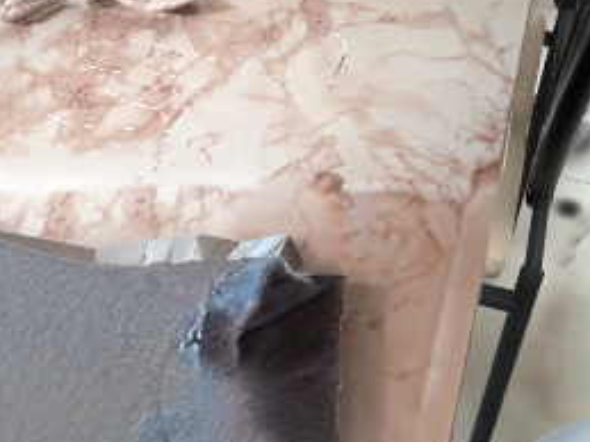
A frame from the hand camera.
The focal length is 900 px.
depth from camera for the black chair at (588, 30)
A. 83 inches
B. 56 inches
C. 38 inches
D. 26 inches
D
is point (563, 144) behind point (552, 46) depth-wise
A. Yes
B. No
B
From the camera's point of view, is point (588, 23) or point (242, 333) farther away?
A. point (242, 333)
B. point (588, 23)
B
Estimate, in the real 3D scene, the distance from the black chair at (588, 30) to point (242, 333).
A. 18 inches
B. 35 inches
A
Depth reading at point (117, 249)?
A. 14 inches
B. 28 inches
A
